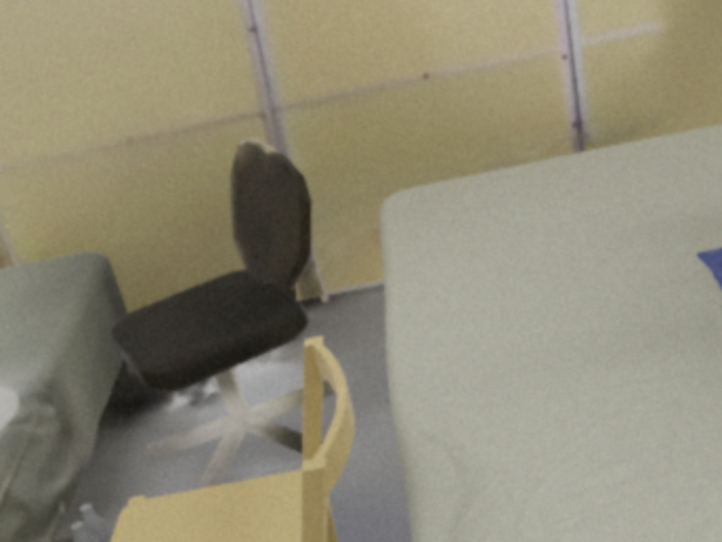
distance from camera to the point at x=248, y=356: 9ft.
distance to the point at x=284, y=217 minus distance to the point at x=345, y=393: 3ft.
viewer distance to the point at x=173, y=438: 10ft.
farther object (the point at x=126, y=515 | the point at x=275, y=173): The point at x=275, y=173.
real distance the office chair at x=271, y=190 to the point at x=126, y=515: 3ft.
